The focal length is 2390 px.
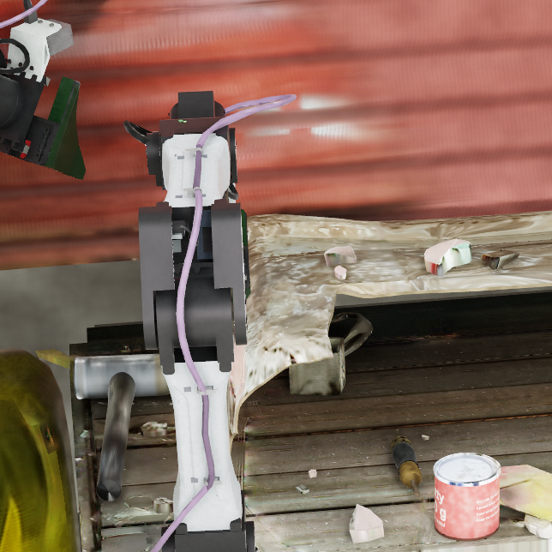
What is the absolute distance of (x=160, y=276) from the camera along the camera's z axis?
2090 millimetres

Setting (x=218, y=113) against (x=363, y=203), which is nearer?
(x=218, y=113)

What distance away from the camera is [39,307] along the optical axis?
388.4 cm

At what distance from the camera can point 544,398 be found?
9.224 ft

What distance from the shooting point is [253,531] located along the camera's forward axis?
225.1cm

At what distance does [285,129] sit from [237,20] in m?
0.155

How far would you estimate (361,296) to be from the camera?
2.583 meters

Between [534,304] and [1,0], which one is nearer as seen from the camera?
[1,0]

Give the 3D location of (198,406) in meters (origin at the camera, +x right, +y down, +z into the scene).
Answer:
(-0.070, 0.118, 2.145)

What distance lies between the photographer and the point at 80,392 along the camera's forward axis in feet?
9.328

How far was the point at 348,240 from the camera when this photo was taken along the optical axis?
2793 millimetres

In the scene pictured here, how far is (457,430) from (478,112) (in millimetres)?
417

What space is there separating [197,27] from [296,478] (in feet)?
1.791

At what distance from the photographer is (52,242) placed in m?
2.879

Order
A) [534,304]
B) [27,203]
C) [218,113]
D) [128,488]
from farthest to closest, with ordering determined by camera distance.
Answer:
[534,304] > [27,203] > [128,488] > [218,113]

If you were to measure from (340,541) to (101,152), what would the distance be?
0.604 m

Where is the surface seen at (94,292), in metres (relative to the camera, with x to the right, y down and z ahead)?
(-0.296, 0.027, 3.891)
